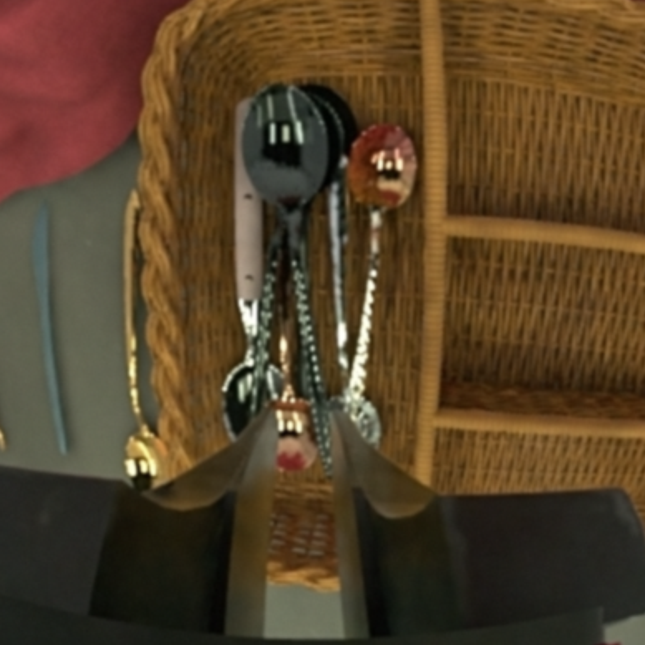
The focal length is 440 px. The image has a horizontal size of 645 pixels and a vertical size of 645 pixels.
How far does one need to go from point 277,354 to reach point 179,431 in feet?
0.223

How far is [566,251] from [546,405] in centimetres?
7.9

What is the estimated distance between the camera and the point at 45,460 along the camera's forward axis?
0.306 metres

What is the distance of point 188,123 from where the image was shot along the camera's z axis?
192 millimetres

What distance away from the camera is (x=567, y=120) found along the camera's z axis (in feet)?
0.610

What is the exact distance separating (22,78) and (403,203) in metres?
0.199

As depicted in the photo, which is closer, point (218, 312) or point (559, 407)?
point (559, 407)

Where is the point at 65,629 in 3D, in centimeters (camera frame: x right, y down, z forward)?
(-1.9, 2.1, 2.2)

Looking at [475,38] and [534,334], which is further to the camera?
[534,334]

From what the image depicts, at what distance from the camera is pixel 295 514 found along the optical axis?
24.7 cm

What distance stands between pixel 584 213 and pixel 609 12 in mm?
103

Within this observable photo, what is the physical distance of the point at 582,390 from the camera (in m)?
0.209

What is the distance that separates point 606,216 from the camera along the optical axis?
191 millimetres

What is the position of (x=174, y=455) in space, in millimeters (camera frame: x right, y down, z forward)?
(-74, 64, 203)

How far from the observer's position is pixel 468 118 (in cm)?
19.5

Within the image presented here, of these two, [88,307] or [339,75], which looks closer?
[339,75]

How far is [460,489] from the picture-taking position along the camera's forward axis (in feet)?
0.781
